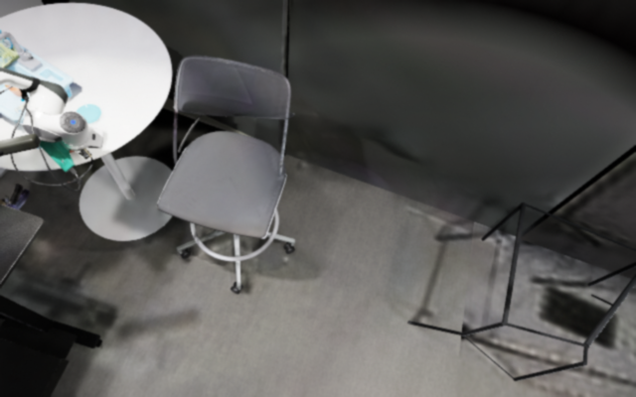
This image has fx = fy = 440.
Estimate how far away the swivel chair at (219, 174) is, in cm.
197.4
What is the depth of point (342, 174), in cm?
299.6
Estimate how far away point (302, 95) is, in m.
2.460
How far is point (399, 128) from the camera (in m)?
2.413
